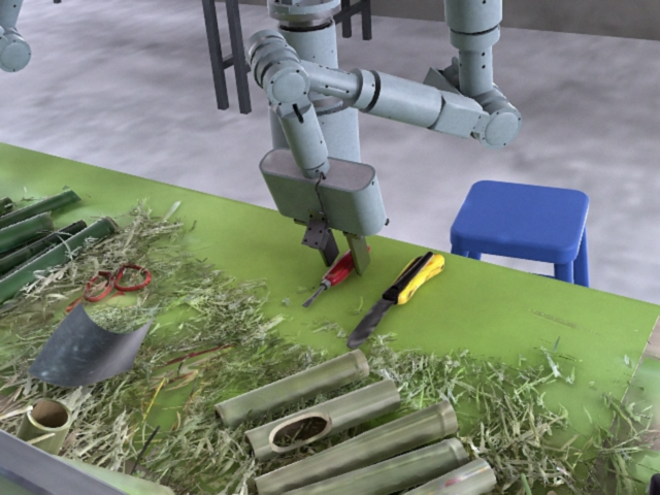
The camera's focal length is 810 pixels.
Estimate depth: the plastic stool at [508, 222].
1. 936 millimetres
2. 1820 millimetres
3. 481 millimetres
2

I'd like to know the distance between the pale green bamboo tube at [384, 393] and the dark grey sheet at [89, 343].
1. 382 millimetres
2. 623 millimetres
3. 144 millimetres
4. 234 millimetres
1

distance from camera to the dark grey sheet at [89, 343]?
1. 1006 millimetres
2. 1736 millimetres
1

